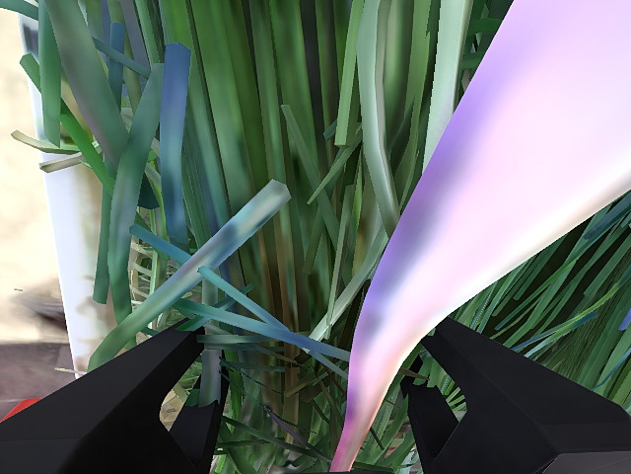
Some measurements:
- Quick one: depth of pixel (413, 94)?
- 0.034 meters
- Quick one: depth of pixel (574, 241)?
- 0.163 meters
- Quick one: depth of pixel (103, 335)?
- 0.126 meters
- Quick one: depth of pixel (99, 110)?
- 0.050 meters
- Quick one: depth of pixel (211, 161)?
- 0.062 meters
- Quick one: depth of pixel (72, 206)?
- 0.114 meters
